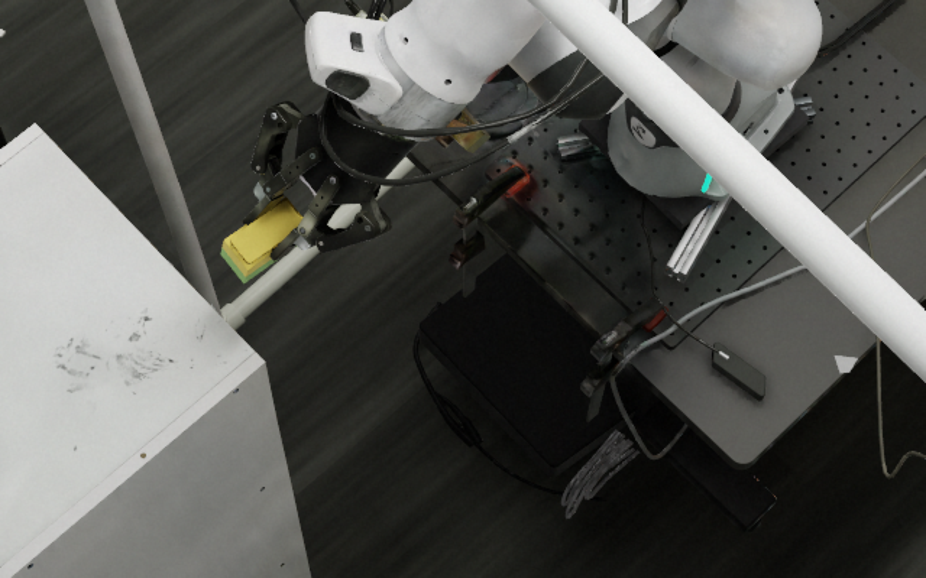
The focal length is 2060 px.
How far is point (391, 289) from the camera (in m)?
3.294
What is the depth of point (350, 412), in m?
3.215
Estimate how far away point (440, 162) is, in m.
2.393
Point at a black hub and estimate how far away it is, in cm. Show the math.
Pixel: (745, 374)
Endpoints: (712, 352), (765, 390)
Apparent size = √((765 - 712)² + (390 - 352)²) = 65 px
True size ≈ 7.3 cm
Depth = focal length × true size / apparent size = 2060 × 7.3 / 65 = 231.4 cm
